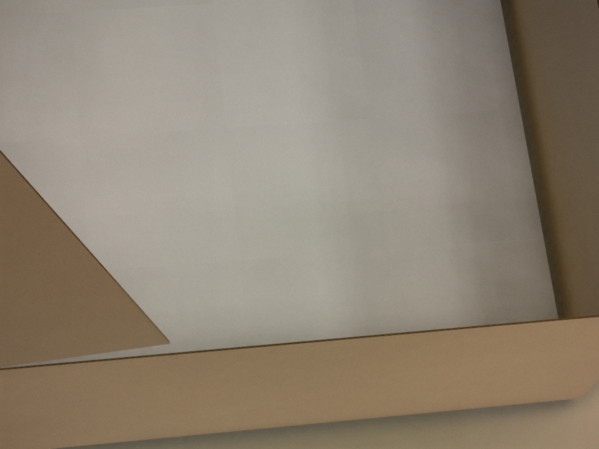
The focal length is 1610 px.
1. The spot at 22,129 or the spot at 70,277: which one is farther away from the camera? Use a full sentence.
Between the spot at 22,129 and the spot at 70,277, the more distant from the lens is the spot at 22,129.
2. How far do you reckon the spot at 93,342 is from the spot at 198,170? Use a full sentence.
The 3D distance between the spot at 93,342 and the spot at 198,170 comes to 11.0 cm.
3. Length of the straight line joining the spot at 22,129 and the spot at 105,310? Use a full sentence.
From the spot at 22,129 to the spot at 105,310 it is 13.1 cm.
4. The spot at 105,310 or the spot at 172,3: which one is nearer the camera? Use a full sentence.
In this photo, of the spot at 105,310 and the spot at 172,3, the one closer to the camera is the spot at 105,310.
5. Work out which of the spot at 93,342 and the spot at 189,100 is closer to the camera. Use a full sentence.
The spot at 93,342 and the spot at 189,100 differ in depth, and the closer of them is the spot at 93,342.
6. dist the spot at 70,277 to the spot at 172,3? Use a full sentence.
The spot at 70,277 and the spot at 172,3 are 16.8 cm apart.
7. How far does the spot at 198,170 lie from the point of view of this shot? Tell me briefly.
The depth of the spot at 198,170 is 40.5 cm.
